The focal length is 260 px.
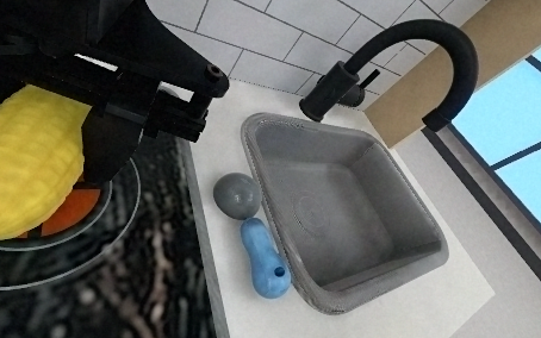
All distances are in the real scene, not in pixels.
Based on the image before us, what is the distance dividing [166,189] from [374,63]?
0.972 feet

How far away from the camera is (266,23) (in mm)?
221

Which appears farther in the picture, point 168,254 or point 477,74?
point 477,74

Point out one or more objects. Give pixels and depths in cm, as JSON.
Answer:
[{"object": "blue-handled toy", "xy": [260, 250], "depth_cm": 15.3}, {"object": "tap spout", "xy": [465, 51], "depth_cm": 21.1}, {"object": "yellow corn cob", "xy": [1, 194], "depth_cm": 6.5}]

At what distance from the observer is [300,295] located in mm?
170

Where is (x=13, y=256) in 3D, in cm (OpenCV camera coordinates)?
(-10.4, 3.5, 9.8)

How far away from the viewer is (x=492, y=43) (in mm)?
295

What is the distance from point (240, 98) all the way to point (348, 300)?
19.2 centimetres

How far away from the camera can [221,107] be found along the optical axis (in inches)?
8.92

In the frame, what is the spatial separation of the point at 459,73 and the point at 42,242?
0.298m

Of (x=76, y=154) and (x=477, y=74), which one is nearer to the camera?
(x=76, y=154)

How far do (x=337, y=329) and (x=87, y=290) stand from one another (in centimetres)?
14.5

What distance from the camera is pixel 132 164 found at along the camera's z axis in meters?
0.147

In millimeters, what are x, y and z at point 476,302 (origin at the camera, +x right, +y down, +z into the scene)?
(204, 132, 282)

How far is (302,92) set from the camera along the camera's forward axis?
12.70 inches

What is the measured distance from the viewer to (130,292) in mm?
115

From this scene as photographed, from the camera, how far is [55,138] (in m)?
0.077

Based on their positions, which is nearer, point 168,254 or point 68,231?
point 68,231
